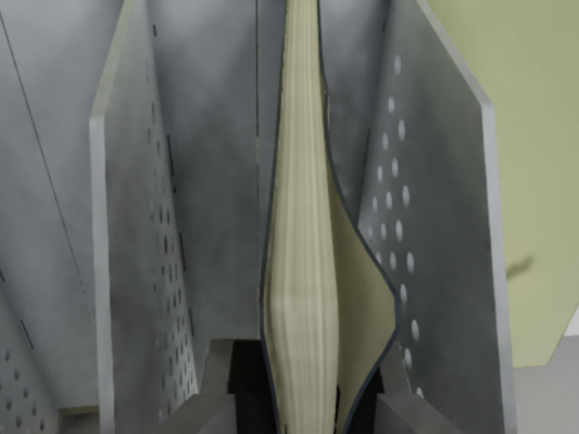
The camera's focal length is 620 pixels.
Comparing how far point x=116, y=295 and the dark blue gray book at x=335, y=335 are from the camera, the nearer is the dark blue gray book at x=335, y=335.
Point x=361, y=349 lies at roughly 10.2 centimetres from the camera.
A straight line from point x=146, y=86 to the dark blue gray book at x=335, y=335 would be 12.5 centimetres long.
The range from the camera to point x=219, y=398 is 11.1 centimetres.
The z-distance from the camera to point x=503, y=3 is 22.2 centimetres.
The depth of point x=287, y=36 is 15.4 centimetres.
